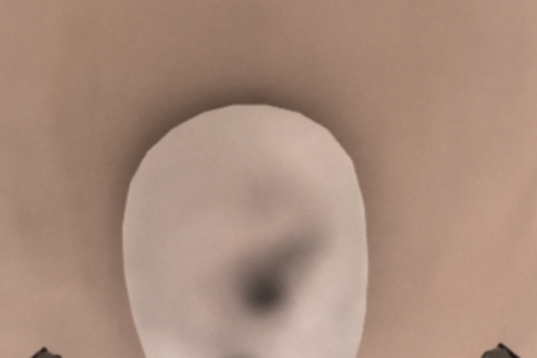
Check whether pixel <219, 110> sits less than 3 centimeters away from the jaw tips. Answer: nope
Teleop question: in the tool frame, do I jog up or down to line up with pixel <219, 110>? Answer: up
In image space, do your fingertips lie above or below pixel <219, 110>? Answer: below
